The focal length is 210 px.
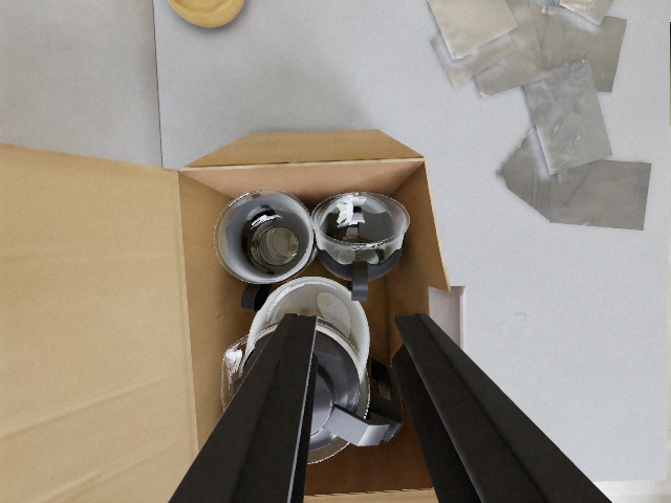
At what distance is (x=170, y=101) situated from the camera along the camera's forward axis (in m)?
0.251

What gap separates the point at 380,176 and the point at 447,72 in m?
0.202

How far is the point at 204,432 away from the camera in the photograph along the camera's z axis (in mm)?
138

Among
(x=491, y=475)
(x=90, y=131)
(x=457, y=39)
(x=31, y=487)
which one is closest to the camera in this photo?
(x=491, y=475)

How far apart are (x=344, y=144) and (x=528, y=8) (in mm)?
297

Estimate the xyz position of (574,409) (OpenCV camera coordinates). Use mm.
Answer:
(291, 193, 261)

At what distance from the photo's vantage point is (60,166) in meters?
0.099

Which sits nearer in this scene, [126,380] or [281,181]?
[126,380]

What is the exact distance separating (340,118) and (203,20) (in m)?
0.180

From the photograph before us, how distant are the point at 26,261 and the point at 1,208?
23 millimetres

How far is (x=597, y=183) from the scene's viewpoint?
0.251 meters

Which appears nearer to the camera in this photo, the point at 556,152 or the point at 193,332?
the point at 193,332

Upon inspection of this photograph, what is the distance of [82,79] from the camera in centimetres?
17.7

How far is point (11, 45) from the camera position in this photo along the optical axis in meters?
0.138

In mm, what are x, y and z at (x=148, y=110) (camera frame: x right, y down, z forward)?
(-209, -157, 239)

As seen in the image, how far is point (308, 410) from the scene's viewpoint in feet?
0.202

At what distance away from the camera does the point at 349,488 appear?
0.134 metres
